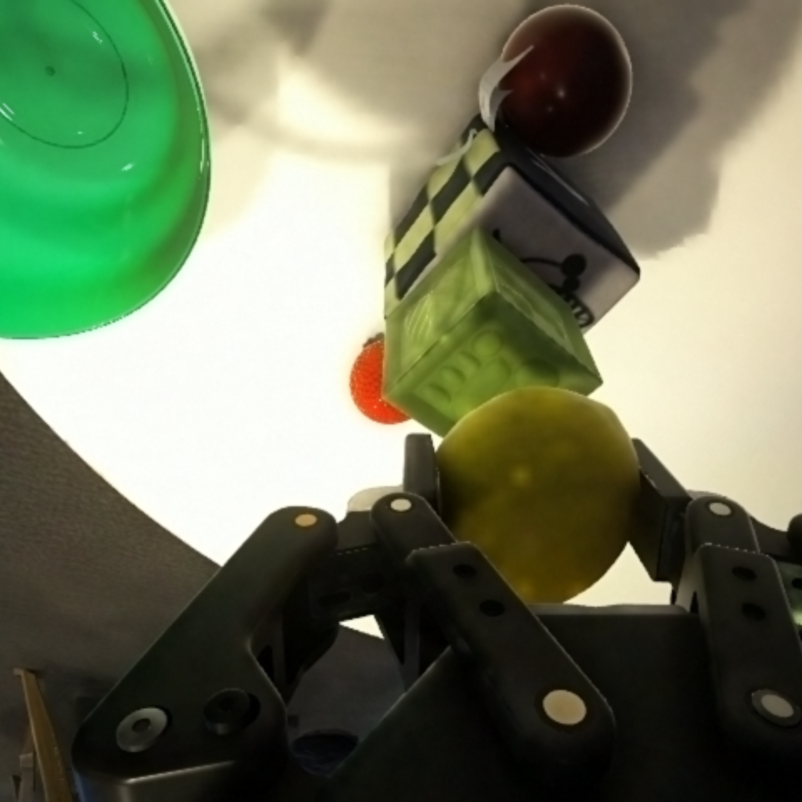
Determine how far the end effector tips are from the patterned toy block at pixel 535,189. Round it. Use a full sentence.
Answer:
The straight-line distance between the gripper tips and the patterned toy block at pixel 535,189 is 10 centimeters.
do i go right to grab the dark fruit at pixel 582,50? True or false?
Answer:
True
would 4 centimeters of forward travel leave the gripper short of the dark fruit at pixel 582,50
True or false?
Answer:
True
